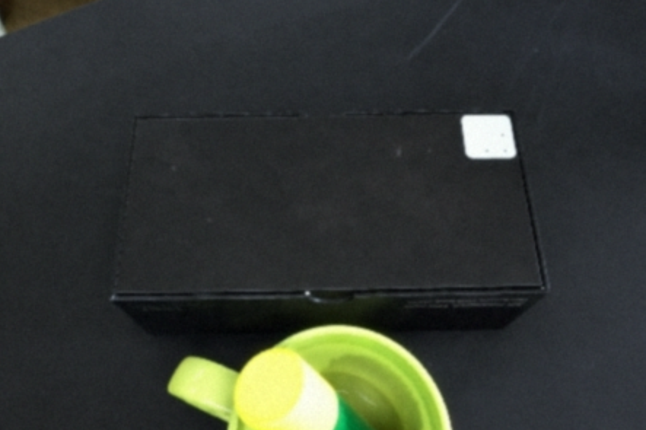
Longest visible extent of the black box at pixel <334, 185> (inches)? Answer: 7.6 in
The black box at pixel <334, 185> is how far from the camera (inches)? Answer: 11.8 in
